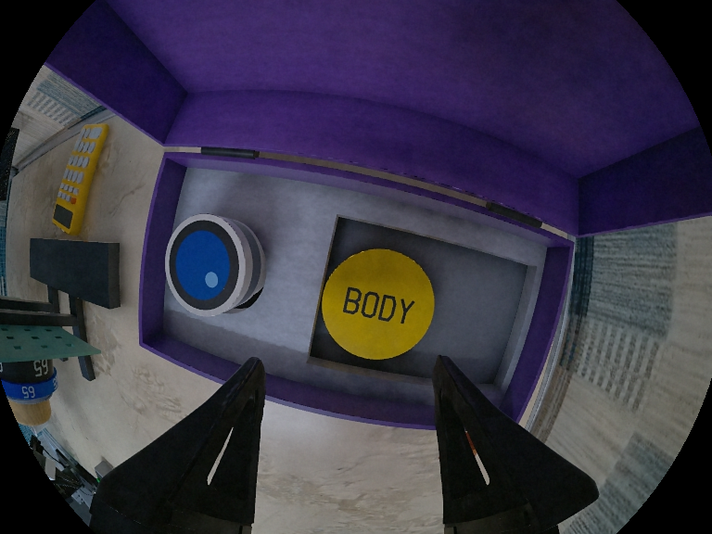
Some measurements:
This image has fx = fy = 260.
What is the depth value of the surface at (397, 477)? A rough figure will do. about 0.19m
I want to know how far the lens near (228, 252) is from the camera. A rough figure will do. about 0.12m
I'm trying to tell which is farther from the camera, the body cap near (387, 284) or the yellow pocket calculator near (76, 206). the yellow pocket calculator
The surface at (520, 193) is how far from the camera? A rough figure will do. about 0.11m
